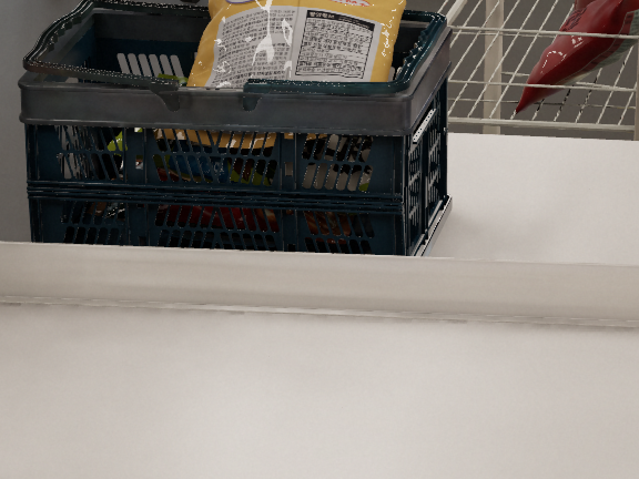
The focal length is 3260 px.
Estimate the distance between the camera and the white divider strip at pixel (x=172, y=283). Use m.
About 2.43 m.

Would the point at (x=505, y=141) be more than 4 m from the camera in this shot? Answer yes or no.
no

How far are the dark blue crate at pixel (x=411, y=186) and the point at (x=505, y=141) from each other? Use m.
My estimate is 0.33 m.

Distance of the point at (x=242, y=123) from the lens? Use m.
2.43 m.

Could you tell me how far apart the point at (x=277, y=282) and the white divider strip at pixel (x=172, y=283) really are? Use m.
Close to 0.08 m.

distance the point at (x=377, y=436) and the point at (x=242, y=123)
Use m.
Just about 0.33 m.

